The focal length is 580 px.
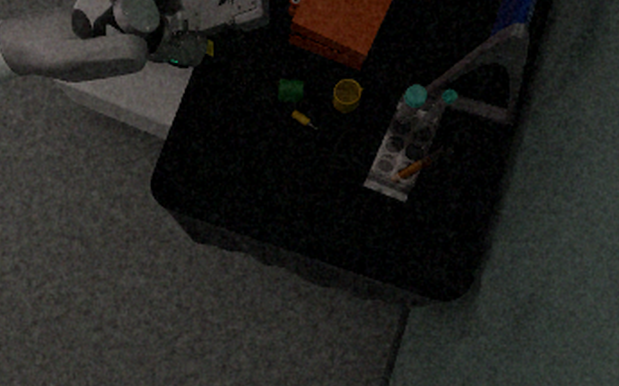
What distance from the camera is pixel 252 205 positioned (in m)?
1.045

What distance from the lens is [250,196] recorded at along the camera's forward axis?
1.049 m

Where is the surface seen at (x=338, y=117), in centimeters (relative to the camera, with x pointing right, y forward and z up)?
(4.9, 108.5, 13.8)

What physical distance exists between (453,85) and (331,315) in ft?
2.834

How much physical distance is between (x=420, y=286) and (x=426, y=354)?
0.321 metres

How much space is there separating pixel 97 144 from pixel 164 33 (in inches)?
46.17

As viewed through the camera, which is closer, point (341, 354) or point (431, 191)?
point (431, 191)

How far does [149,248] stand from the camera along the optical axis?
1764 millimetres

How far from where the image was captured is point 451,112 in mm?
1089

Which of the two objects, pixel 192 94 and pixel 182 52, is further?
pixel 192 94

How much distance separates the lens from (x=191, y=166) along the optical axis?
106.0 cm

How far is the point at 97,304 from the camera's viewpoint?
172.3cm

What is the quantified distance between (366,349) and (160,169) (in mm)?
932

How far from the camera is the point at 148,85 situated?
160.9cm

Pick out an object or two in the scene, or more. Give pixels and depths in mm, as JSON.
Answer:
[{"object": "case", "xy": [361, 6], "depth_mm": 1054}, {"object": "clear test tube rack", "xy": [402, 148], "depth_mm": 996}]

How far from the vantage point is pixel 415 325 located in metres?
1.510

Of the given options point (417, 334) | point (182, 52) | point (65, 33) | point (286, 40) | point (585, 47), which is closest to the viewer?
point (65, 33)

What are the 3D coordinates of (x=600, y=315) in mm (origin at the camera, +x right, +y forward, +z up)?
(271, 578, -116)
